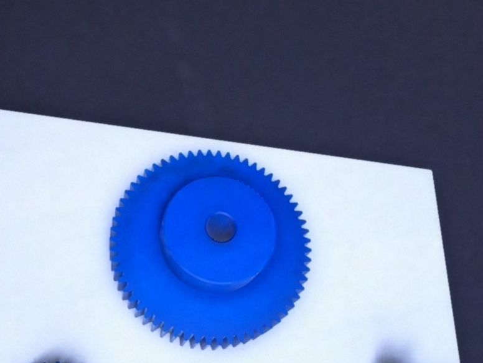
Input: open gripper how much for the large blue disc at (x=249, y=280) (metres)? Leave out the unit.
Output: 0.062
